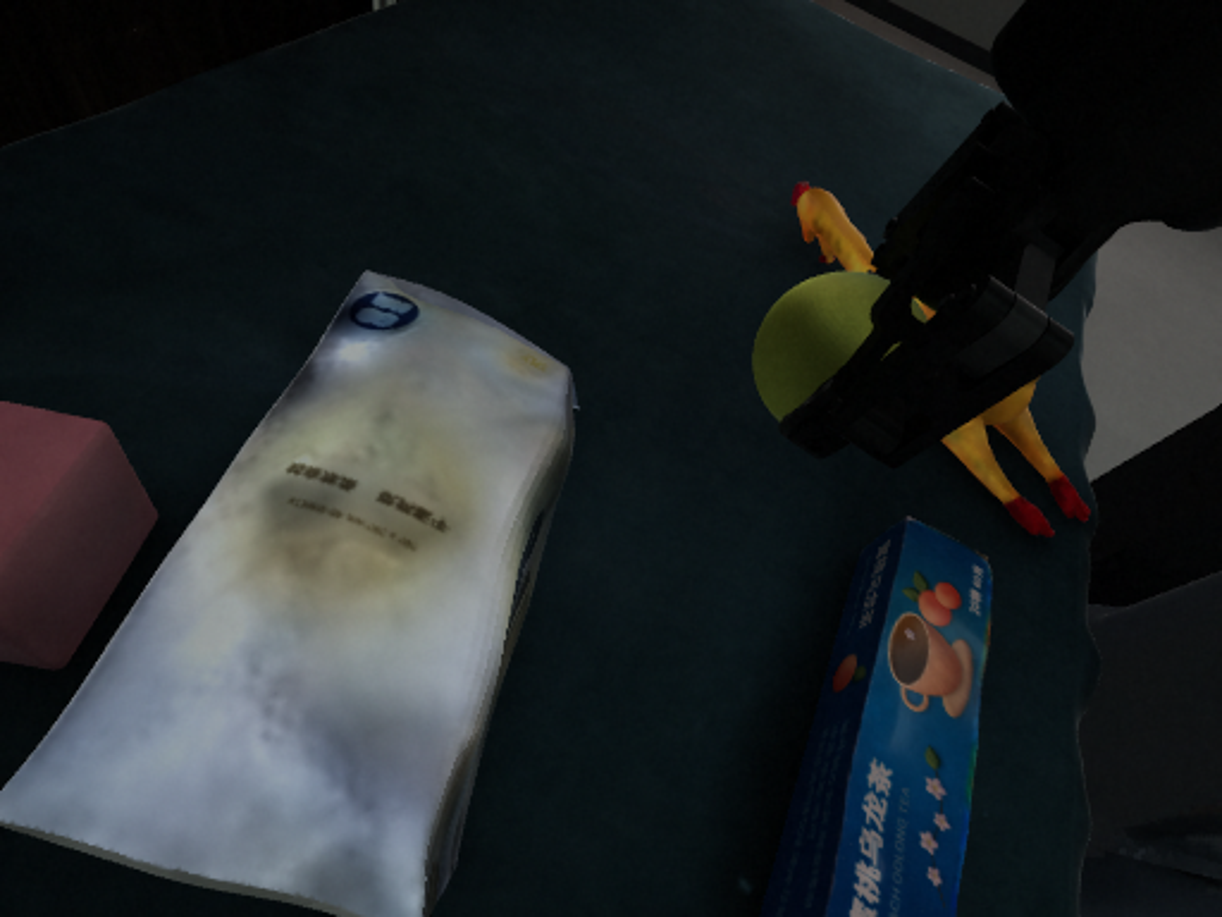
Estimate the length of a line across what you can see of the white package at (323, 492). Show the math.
True size ≈ 20.9 cm
Endpoints: (211, 887), (386, 274)
Size in the image = √((386 − 211)² + (887 − 274)²) = 637 px
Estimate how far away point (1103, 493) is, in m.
0.731
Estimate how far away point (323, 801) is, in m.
0.151
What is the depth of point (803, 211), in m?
0.510
